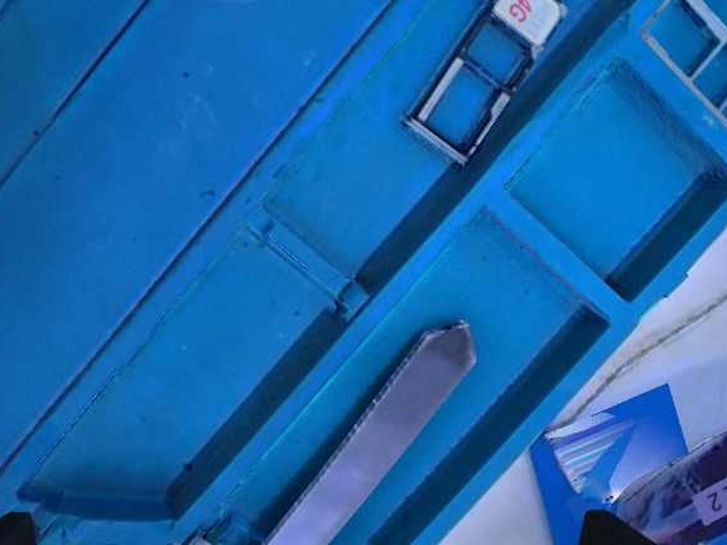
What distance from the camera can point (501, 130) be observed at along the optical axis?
16.9 centimetres

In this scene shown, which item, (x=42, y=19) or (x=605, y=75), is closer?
(x=42, y=19)

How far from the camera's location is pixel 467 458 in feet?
0.605

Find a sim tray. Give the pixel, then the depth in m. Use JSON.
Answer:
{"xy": [513, 17], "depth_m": 0.161}

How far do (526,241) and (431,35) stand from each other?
4.7 centimetres

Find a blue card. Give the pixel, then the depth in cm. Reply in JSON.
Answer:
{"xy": [588, 471], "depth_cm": 19.7}

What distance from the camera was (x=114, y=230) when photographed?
6.30 inches

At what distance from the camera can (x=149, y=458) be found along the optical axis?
0.174 meters

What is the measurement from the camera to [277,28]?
15.6cm

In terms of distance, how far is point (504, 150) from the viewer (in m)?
0.161

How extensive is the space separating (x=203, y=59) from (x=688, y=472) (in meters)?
0.153

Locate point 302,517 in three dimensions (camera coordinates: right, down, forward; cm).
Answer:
(-1.4, 5.5, 17.6)

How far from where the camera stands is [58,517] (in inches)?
6.42

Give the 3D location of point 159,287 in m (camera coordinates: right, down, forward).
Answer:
(-0.042, 0.003, 0.160)

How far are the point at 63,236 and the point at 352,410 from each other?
7.4cm

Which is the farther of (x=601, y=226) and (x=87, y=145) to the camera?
(x=601, y=226)

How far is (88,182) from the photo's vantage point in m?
0.157

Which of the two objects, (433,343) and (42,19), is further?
(433,343)
